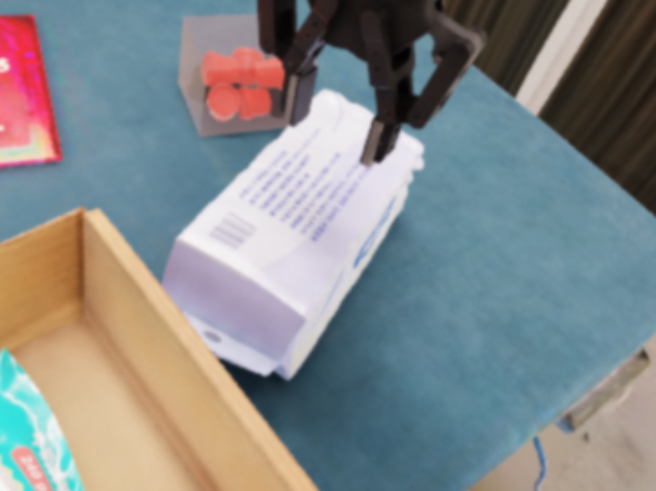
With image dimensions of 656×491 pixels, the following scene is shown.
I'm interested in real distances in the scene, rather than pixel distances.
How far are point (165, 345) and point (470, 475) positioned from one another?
0.801 ft

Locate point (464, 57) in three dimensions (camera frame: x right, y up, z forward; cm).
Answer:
(6.9, 9.6, 33.8)

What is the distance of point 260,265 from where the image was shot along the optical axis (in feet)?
1.422

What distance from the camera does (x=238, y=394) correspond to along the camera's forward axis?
36.2cm

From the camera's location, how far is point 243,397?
14.22 inches

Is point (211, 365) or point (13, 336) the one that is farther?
point (13, 336)

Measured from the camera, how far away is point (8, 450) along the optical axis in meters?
0.380

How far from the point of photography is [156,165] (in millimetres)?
600

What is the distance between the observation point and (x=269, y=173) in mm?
485

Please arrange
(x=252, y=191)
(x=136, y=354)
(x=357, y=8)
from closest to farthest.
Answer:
(x=357, y=8)
(x=136, y=354)
(x=252, y=191)

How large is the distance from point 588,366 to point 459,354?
0.113 m

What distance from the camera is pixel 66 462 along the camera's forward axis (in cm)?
39.3

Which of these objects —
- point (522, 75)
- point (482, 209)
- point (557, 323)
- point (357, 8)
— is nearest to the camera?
point (357, 8)

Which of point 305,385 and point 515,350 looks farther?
point 515,350

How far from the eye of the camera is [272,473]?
34.6 cm

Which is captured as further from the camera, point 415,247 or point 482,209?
point 482,209

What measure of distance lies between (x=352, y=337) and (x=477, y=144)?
29.7 centimetres

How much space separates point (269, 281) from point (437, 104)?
155mm

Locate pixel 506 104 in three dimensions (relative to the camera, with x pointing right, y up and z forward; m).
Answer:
(0.207, 0.164, 0.776)

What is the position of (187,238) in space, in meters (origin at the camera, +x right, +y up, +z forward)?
(-0.094, 0.005, 0.436)

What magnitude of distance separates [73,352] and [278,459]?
0.667 feet

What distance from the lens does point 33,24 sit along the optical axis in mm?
674

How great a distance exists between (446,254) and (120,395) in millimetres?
312
